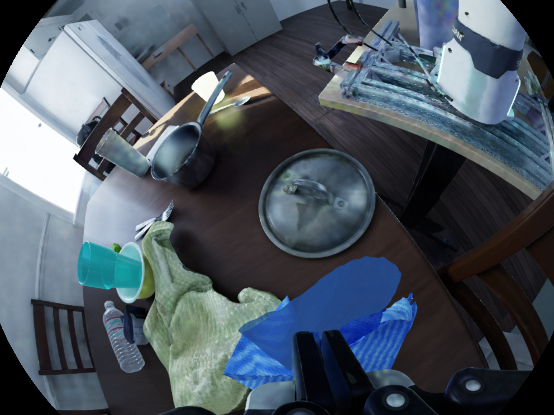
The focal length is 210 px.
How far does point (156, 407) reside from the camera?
26.3 cm

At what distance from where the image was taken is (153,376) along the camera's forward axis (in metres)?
0.299

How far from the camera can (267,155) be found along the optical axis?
1.321 ft

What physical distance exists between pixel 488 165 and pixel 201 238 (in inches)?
22.06

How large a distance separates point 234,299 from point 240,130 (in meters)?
0.368

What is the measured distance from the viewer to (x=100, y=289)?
0.475 meters

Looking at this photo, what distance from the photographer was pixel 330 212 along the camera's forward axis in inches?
11.96

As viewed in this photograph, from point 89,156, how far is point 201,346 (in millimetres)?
1004

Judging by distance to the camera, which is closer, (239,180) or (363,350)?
(363,350)

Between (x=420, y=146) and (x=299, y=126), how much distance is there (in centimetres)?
105.5

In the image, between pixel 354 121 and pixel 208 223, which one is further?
pixel 354 121

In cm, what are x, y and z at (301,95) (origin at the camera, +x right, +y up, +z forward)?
(20.5, 93.2, 154.7)

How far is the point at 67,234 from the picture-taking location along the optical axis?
3.114ft

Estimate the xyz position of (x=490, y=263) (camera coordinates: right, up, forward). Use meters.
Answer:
(0.239, -0.064, 0.140)

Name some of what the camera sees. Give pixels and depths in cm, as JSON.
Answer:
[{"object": "teal cup", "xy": [120, 268], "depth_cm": 31.4}, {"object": "chair", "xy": [507, 237], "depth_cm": 11.1}, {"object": "pot lid", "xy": [308, 183], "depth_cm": 28.5}, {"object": "metal pot", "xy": [190, 165], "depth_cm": 38.6}]

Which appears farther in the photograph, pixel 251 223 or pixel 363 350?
pixel 251 223

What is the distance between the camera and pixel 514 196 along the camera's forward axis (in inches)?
25.98

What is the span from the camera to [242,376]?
88 mm
